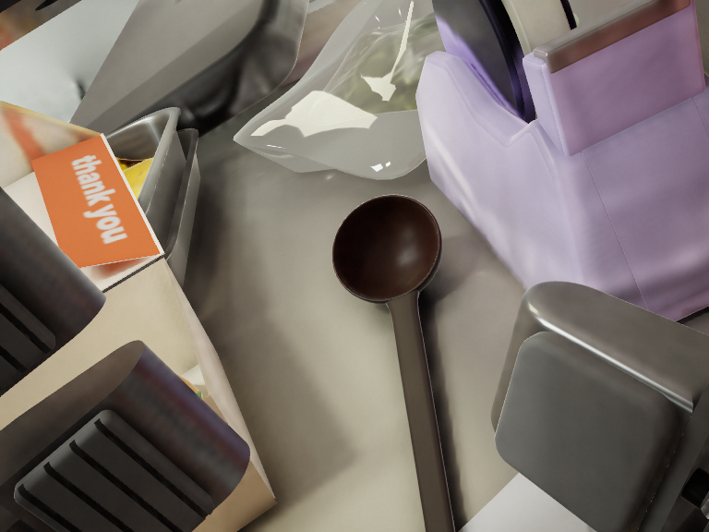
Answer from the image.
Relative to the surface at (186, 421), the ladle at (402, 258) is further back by 17.9cm.
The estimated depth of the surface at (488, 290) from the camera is 22.9cm.
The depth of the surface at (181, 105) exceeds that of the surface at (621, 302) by 42.9cm.
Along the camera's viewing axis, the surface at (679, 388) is 6.2cm out.
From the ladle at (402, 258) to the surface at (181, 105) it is 32.4cm.
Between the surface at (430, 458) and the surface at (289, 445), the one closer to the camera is the surface at (430, 458).
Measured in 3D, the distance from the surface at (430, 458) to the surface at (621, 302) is 10.5cm.
